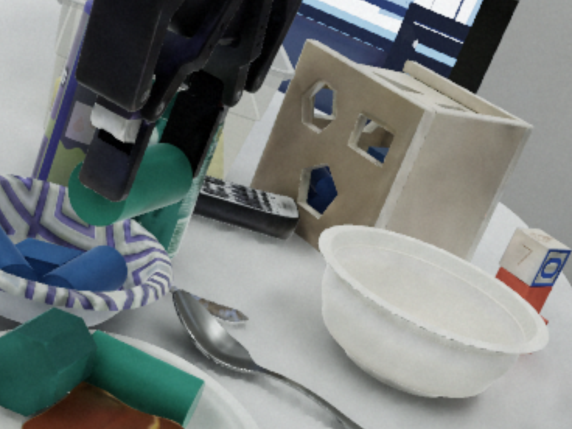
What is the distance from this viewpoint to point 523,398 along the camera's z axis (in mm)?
713

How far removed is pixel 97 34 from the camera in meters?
0.37

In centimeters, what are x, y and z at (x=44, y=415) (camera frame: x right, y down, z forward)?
(-10.8, 8.9, 46.1)

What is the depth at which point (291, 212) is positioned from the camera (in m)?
0.81

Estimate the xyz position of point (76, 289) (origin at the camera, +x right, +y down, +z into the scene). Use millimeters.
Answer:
(-111, 40, 548)

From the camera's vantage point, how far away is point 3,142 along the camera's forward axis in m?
0.79

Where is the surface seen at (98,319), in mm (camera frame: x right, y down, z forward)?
(-101, 56, 559)

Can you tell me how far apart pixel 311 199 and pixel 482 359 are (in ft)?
0.86

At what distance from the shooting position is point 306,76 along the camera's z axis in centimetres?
83.8

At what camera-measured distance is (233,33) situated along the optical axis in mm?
433

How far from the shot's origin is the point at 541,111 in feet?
7.32

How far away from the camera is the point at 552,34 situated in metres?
2.19

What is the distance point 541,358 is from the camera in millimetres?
794
